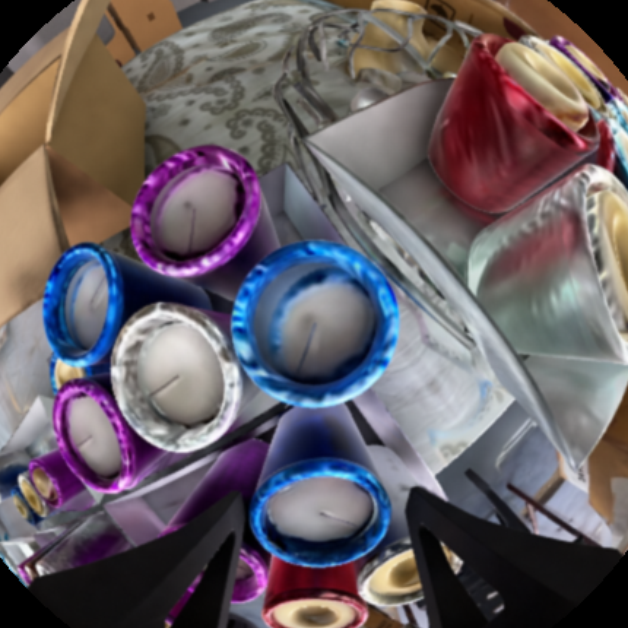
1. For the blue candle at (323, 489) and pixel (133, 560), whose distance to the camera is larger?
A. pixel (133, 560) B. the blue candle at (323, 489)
B
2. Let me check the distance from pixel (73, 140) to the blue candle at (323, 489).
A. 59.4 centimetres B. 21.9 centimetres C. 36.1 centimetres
B
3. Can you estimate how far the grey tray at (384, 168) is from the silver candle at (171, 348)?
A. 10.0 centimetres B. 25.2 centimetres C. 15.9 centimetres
A
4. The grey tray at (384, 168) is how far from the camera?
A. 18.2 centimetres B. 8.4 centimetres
B
